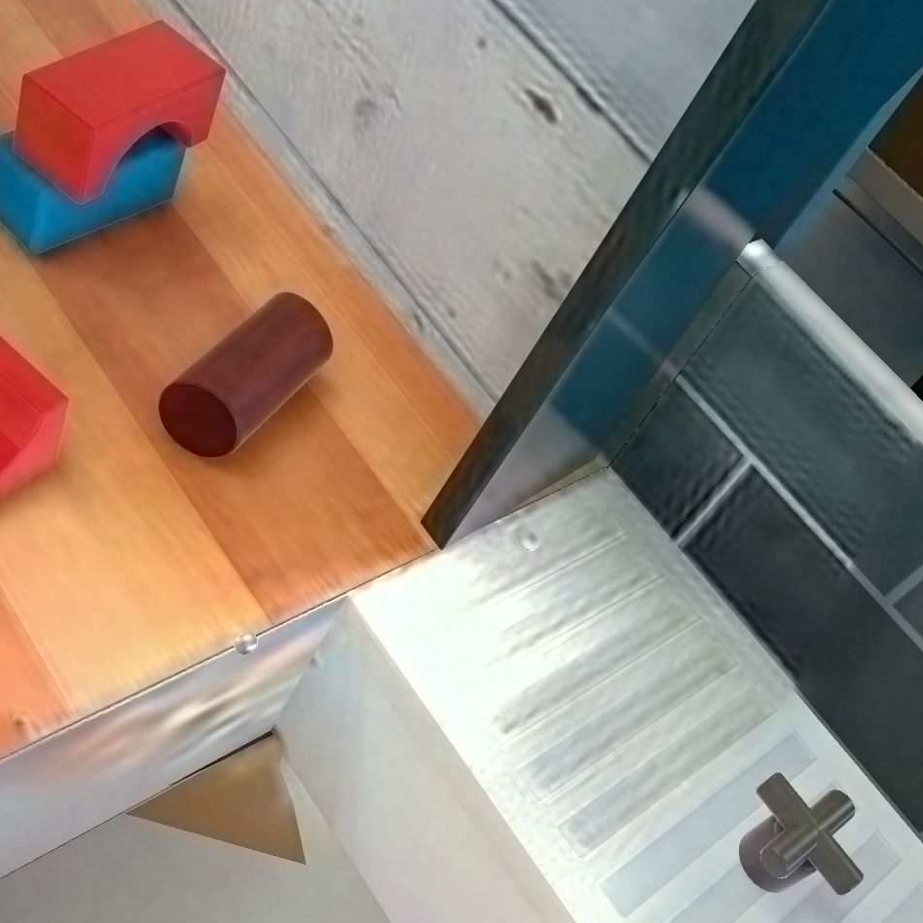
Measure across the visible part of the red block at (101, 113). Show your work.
Physical size ≈ 6.8 cm
Edge pixels: (19, 156), (210, 57)
Size in pixels = √((210 − 19)² + (156 − 57)²) = 215 px
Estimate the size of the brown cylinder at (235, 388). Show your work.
Physical size ≈ 6.1 cm
Edge pixels: (174, 440), (322, 315)
Size in pixels = √((322 − 174)² + (440 − 315)²) = 194 px
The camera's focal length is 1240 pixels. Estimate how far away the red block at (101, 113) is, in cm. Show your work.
Depth = focal length × physical size ÷ size in pixels = 1240 × 6.8 ÷ 215 = 39.2 cm
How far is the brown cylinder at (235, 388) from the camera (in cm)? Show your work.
Depth = focal length × physical size ÷ size in pixels = 1240 × 6.1 ÷ 194 = 39.0 cm
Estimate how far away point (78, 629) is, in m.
0.325
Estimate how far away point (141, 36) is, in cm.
39.5
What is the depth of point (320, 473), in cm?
38.5
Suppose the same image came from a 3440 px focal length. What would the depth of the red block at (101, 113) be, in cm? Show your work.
Depth = focal length × physical size ÷ size in pixels = 3440 × 6.8 ÷ 215 = 108.8 cm
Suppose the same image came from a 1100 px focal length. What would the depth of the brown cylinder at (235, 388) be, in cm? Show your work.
Depth = focal length × physical size ÷ size in pixels = 1100 × 6.1 ÷ 194 = 34.6 cm
